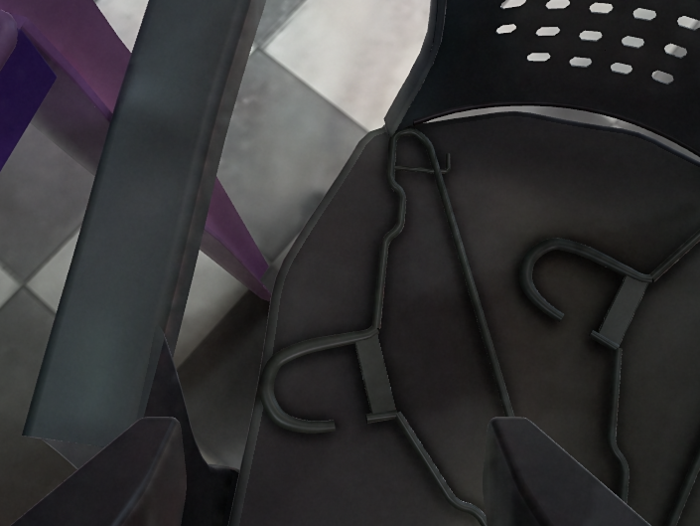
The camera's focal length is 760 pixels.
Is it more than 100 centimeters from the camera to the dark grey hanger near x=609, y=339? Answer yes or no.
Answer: no
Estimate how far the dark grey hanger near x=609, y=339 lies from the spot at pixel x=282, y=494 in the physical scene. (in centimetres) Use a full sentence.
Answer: The real-world distance between the spot at pixel x=282, y=494 and the dark grey hanger near x=609, y=339 is approximately 25.1 centimeters.
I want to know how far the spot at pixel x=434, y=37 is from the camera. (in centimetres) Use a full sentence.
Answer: The estimated depth of the spot at pixel x=434, y=37 from the camera is 52.2 centimeters.
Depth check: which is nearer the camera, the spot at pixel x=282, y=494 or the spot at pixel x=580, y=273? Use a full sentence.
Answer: Depth-wise, of the spot at pixel x=282, y=494 and the spot at pixel x=580, y=273, the nearer is the spot at pixel x=282, y=494.
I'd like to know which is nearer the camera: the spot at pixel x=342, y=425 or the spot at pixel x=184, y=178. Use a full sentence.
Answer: Between the spot at pixel x=342, y=425 and the spot at pixel x=184, y=178, the one that comes first in depth is the spot at pixel x=184, y=178.
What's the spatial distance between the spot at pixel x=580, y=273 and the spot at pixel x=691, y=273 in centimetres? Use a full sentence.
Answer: The distance from the spot at pixel x=580, y=273 to the spot at pixel x=691, y=273 is 8.2 centimeters.
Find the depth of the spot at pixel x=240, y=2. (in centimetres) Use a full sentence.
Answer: The range from the camera to the spot at pixel x=240, y=2 is 37.2 centimeters.
